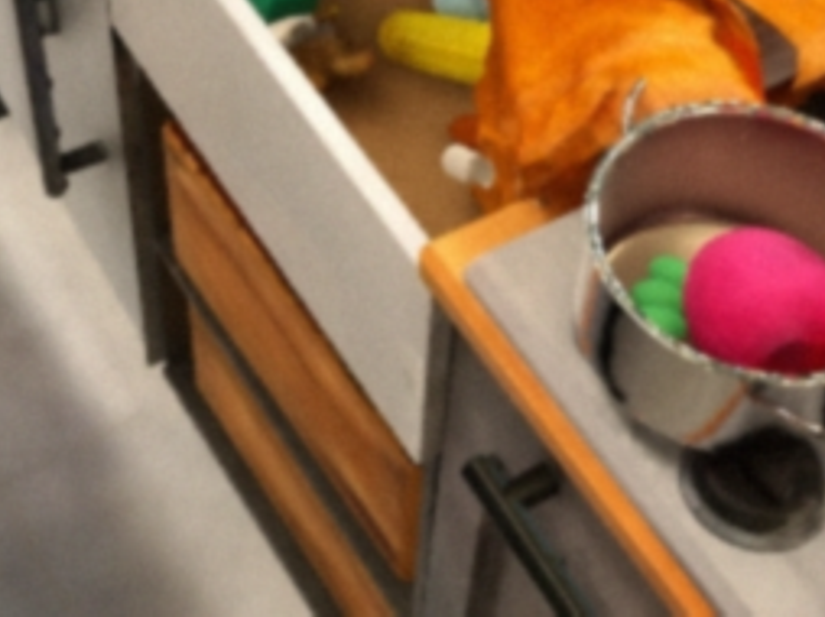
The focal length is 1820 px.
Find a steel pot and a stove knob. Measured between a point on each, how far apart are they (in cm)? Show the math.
Steel pot: at (667, 170), depth: about 71.9 cm
Stove knob: at (751, 491), depth: about 67.4 cm
Gap in the image plane: about 12.2 cm
Depth gap = 71.9 - 67.4 = 4.5 cm
Total distance = sqrt(gap in the image plane^2 + depth gap^2) = sqrt(12.2^2 + 4.5^2) = 13.0 cm
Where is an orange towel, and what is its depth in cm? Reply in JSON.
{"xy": [605, 11], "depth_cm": 73.8}
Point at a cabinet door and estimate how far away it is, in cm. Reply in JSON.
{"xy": [95, 131], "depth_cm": 122.0}
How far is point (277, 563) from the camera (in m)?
1.298
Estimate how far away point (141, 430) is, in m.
1.361
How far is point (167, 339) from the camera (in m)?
1.302
